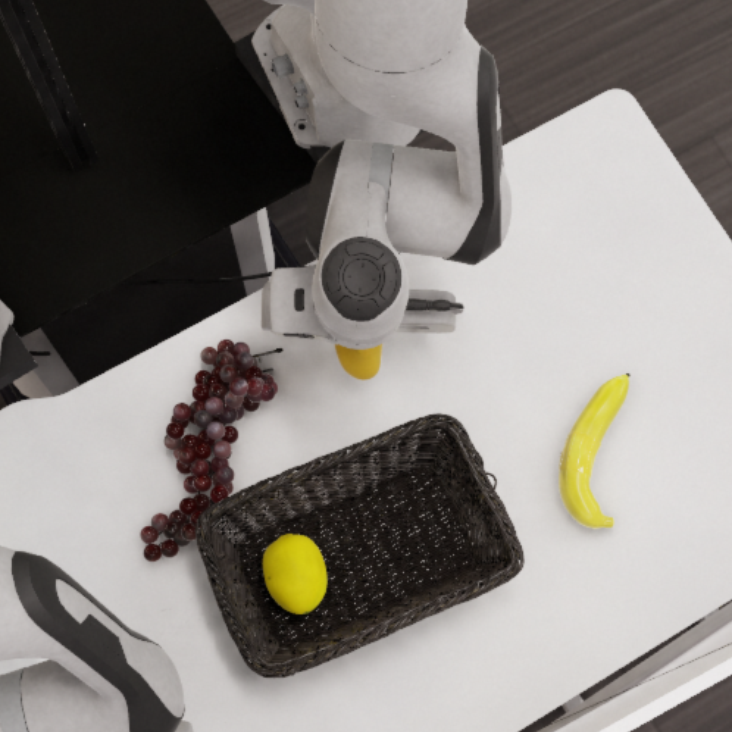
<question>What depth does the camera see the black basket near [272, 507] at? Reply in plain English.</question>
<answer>About 138 cm from the camera.</answer>
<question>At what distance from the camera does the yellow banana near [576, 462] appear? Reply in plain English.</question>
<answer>That's 141 cm.</answer>
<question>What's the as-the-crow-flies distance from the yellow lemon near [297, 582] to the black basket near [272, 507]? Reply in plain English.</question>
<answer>Somewhere around 9 cm.</answer>
